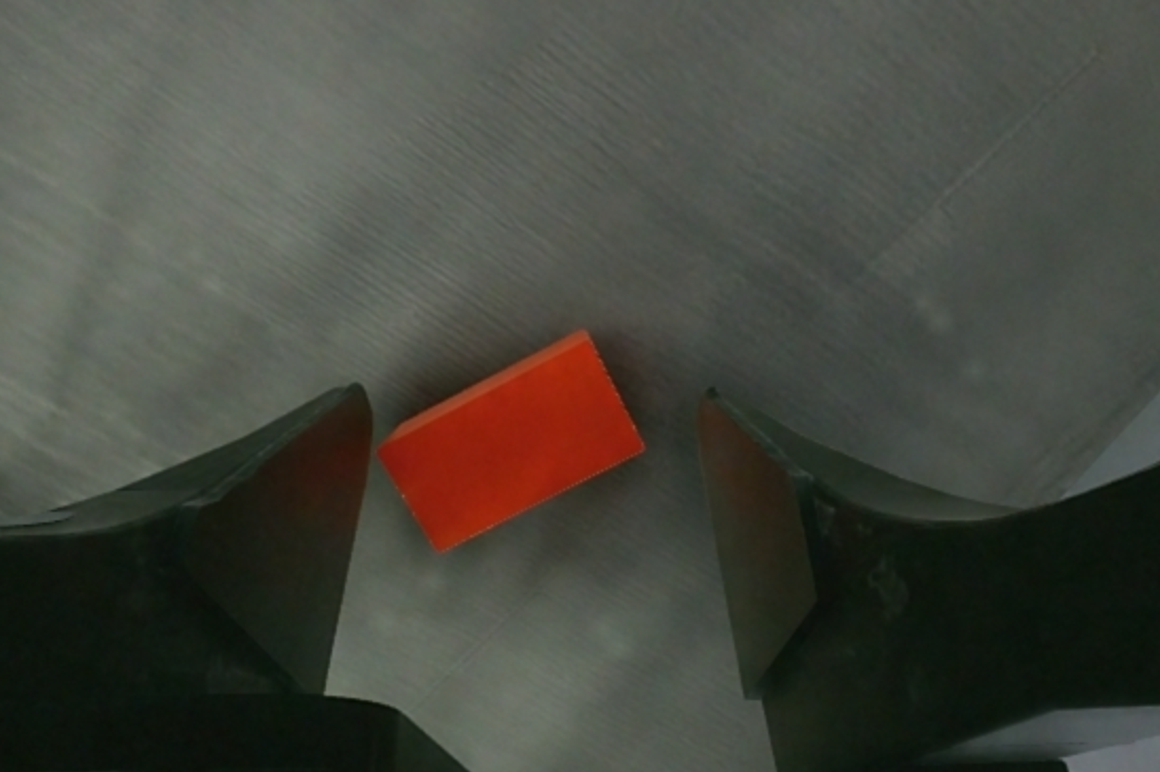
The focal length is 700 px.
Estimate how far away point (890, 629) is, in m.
0.074
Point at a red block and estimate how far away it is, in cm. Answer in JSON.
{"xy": [528, 432], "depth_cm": 14.3}
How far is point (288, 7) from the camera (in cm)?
14.3
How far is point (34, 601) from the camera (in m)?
0.060
